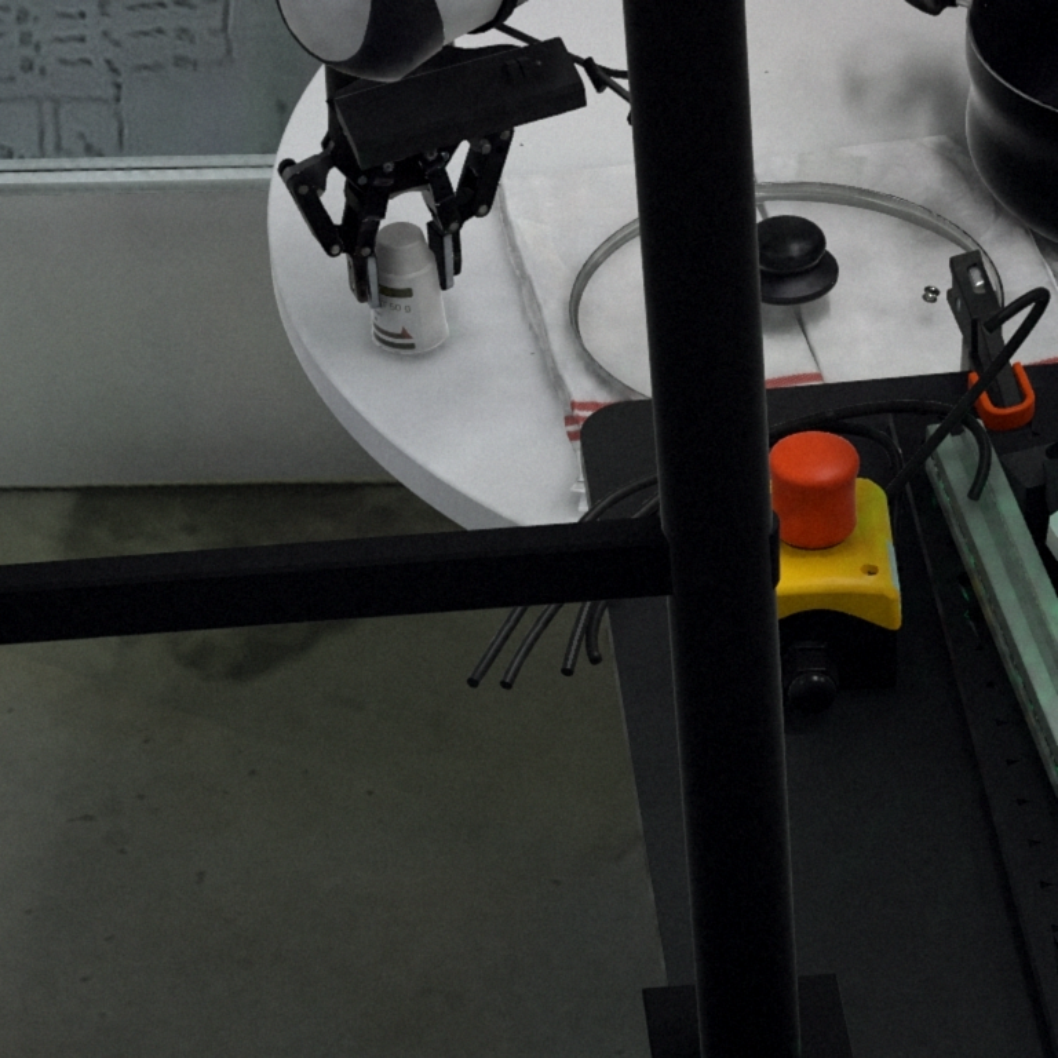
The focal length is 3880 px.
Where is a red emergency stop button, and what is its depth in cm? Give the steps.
Location: (827, 460)
Edges: (812, 431), (818, 546)
Apparent span = √((818 - 812)² + (546 - 431)²) = 115 px
Physical span ≈ 4.9 cm
Depth = focal length × physical span / apparent span = 3880 × 4.9 / 115 = 165.3 cm
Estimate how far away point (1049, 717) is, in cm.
157.1
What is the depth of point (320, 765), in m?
3.009
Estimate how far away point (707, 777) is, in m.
1.371
